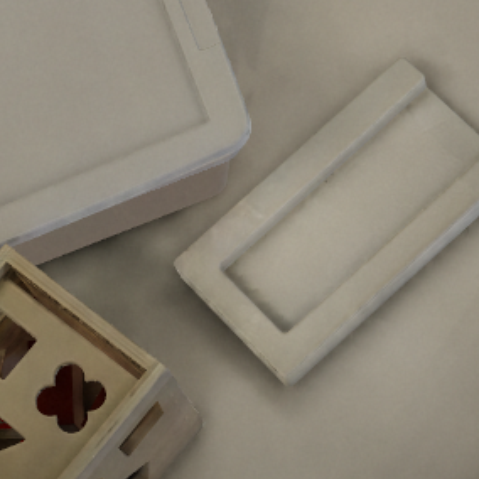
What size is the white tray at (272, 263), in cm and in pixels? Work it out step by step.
Real size ≈ 22.1 cm
Edge pixels: (229, 326), (460, 116)
Size in the image = √((460 - 229)² + (326 - 116)²) = 312 px
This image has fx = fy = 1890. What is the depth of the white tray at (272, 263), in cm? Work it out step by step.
Depth = focal length · real size / size in the image = 1890 · 22.1 / 312 = 133.9 cm
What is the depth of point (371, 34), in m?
1.367
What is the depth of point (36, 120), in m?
1.270
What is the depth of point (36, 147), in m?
1.264
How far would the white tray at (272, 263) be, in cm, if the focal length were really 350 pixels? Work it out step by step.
Depth = focal length · real size / size in the image = 350 · 22.1 / 312 = 24.8 cm
